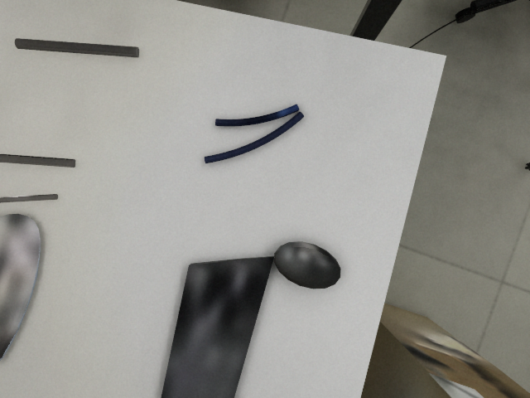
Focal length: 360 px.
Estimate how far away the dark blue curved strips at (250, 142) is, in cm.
50.2
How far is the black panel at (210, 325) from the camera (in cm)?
49.7
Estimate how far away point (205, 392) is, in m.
0.50
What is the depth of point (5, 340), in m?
0.51
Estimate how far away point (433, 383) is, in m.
0.64
